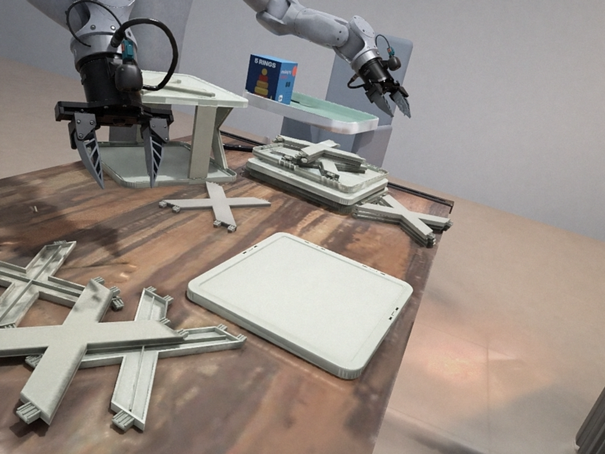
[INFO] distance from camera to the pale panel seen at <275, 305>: 60.0 cm.
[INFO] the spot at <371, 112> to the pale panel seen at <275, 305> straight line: 147.9 cm.
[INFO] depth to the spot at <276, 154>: 112.0 cm.
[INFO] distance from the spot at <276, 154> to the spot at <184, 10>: 40.2 cm.
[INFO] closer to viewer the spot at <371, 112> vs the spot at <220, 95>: The spot at <220, 95>.
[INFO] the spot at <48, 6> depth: 60.1 cm.
